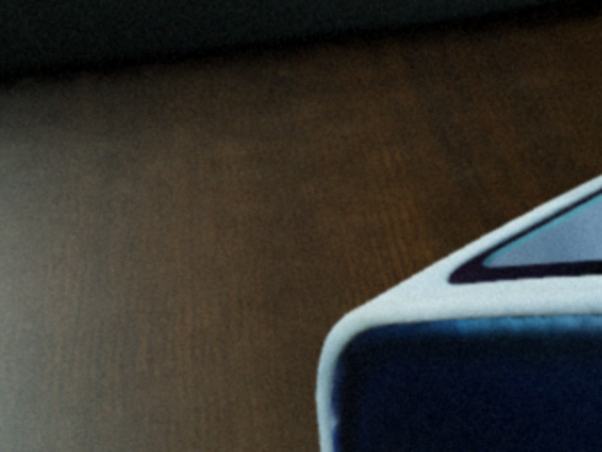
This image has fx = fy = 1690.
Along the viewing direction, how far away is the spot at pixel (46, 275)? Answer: 44 centimeters
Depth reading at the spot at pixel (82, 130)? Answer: 53 centimeters
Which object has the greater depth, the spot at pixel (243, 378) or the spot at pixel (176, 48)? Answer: the spot at pixel (176, 48)
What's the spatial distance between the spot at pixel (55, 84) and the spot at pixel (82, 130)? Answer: 5 centimeters
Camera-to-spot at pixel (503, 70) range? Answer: 54 centimeters
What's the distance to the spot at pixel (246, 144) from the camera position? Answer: 51 centimeters
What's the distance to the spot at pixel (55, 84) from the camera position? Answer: 58 centimeters
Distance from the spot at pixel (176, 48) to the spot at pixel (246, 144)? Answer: 7 centimeters
